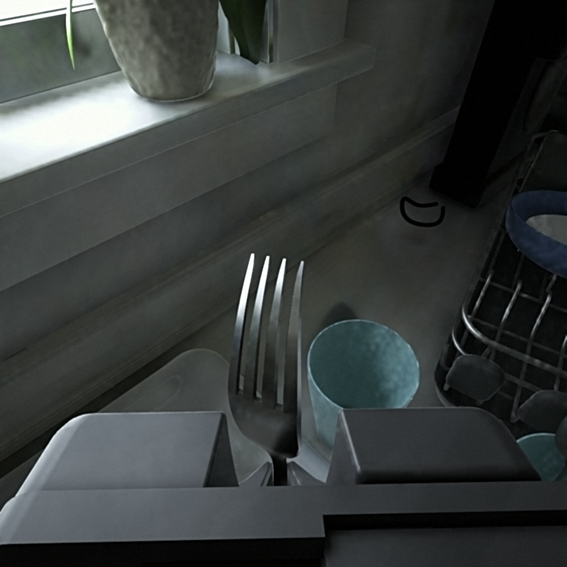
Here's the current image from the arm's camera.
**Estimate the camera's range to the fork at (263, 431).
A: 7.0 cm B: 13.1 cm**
B: 13.1 cm

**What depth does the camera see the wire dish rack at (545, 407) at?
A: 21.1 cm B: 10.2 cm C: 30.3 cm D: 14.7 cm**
C: 30.3 cm

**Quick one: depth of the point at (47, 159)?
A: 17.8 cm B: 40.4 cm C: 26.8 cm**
C: 26.8 cm

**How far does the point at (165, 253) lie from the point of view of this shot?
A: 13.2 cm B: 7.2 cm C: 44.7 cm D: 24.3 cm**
C: 44.7 cm

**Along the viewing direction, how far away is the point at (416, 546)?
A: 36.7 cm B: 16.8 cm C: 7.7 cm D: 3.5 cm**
D: 3.5 cm

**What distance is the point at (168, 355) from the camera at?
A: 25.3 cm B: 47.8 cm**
B: 47.8 cm

